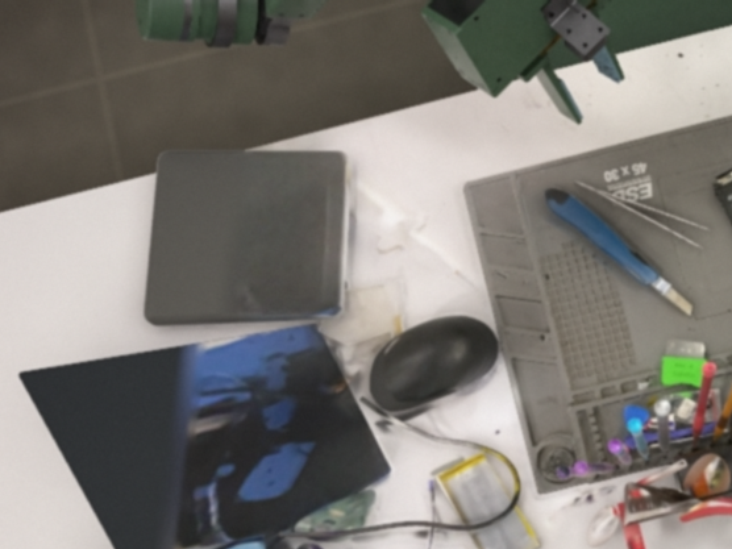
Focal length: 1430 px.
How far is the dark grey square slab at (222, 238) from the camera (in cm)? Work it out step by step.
Actual size: about 18.0 cm
Edge pixels: (150, 238), (347, 238)
Apparent size = 347 - 150 = 197 px
Depth = focal length * actual size / apparent size = 1430 * 18.0 / 197 = 130.7 cm
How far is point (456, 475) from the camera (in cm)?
125.8
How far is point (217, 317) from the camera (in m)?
1.281
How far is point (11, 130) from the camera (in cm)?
213.3
